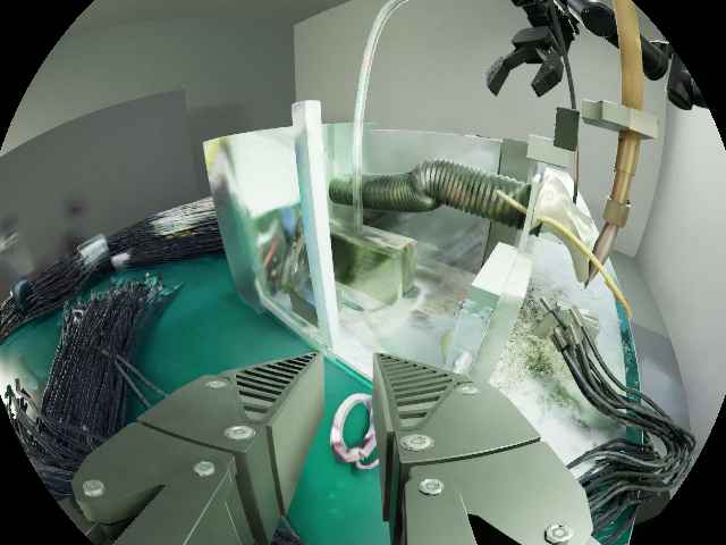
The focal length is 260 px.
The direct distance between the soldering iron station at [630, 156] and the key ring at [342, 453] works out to 10.5 inches.
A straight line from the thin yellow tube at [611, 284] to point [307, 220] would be 8.0 inches long.
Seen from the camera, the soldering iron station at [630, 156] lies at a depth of 3.7 inches.
